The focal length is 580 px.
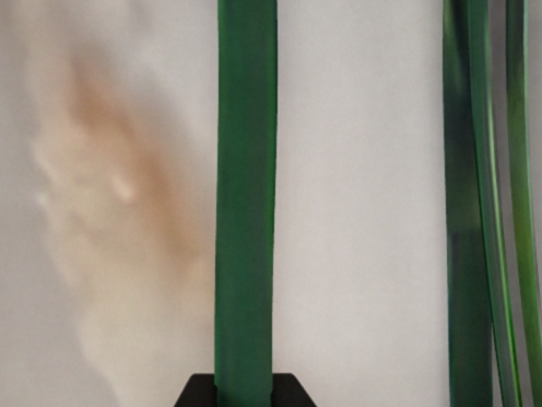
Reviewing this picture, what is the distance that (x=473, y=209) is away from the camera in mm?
119

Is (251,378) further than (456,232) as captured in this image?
No

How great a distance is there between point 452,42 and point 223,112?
53 millimetres

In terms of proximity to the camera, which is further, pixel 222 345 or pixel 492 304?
pixel 492 304

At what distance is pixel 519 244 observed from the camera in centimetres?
11.9

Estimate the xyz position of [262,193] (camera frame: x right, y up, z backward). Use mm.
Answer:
(-1, 1, -86)

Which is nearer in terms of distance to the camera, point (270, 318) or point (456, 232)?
point (270, 318)

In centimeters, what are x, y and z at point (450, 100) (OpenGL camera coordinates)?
(3.4, 1.9, -11.6)

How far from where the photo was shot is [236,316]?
3.37 inches

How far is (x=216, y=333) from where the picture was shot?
0.281ft

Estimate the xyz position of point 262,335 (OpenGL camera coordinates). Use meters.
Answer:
(-0.001, -0.019, -0.085)

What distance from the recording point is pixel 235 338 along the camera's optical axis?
0.086 metres

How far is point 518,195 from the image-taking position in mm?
116

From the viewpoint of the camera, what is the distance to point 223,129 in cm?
8.5

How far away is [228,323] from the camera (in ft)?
0.281

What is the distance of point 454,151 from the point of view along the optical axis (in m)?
0.118

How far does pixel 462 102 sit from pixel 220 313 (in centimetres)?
6.4

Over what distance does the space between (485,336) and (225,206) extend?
6.8 centimetres

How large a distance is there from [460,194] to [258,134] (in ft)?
0.169
